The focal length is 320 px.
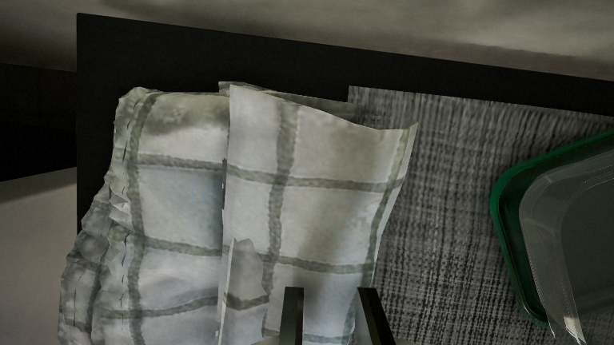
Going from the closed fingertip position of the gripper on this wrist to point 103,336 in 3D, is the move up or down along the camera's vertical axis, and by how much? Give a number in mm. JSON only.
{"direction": "down", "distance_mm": 18}

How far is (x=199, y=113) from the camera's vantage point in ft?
0.378

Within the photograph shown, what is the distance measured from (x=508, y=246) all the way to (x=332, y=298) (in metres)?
0.095

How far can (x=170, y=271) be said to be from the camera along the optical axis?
132 mm

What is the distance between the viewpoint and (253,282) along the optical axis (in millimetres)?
126

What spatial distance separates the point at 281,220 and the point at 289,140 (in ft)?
0.102

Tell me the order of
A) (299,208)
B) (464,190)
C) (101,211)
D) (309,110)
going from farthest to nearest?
1. (464,190)
2. (101,211)
3. (299,208)
4. (309,110)

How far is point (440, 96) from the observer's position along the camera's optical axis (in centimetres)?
15.5

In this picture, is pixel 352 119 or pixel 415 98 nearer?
pixel 352 119

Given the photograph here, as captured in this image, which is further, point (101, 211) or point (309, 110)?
point (101, 211)

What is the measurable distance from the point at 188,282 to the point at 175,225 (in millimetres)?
30

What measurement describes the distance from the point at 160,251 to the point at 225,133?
56 millimetres

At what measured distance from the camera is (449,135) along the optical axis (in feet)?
0.520

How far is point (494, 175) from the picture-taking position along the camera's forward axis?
0.531 ft

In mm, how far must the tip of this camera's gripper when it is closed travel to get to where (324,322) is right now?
10

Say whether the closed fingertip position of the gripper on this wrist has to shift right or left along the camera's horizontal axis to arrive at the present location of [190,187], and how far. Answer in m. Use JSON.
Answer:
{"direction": "left", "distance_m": 0.055}

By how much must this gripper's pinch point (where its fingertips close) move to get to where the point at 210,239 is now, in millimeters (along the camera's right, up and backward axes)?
(-48, 27, -2)

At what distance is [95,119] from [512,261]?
217mm

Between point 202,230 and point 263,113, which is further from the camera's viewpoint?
point 202,230

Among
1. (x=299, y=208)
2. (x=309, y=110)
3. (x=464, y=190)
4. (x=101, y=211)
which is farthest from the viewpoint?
(x=464, y=190)

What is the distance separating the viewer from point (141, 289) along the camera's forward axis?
135 mm

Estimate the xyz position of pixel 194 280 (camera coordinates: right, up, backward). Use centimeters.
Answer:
(-4.8, -4.6, -13.9)

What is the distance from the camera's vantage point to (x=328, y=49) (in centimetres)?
15.3

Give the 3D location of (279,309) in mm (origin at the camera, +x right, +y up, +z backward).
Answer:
(-11, -57, -134)

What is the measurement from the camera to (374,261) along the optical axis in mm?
126

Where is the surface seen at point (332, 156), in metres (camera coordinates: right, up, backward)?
(0.008, 0.005, -0.100)
